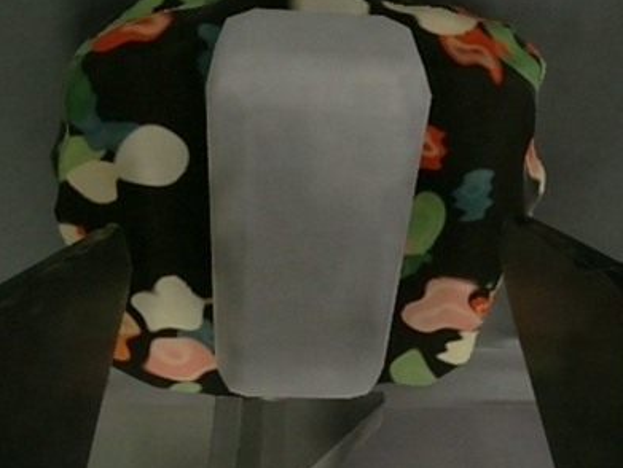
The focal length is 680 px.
How far is the spot at pixel (x=287, y=237) from the whitish box at (x=362, y=107)? Tell me briefly.
Just about 1.2in.
Tell me how far into the scene the spot at pixel (x=617, y=202) sits, measured from the camera. Tell me briefly.
Somewhere near 9.1in.
From the camera's point of view, how much farther is the spot at pixel (x=117, y=35) than the spot at pixel (x=314, y=46)? Tell me briefly.
Approximately 1.1in.
Does the gap between the lens and the whitish box at (x=362, y=107) exceed 6in? Write 1 for yes and 0 for no.
0
Am I right that the spot at pixel (x=61, y=347) is closer to the camera than the spot at pixel (x=50, y=74), or not? Write 1 for yes and 0 for no.
1
Find the distance between the spot at pixel (x=450, y=261) and the camera. Tell me briefly.
Looks like 7.0in.
Along the viewing direction, how far away is the spot at pixel (x=287, y=237)? Tell me briefly.
About 5.2in from the camera.
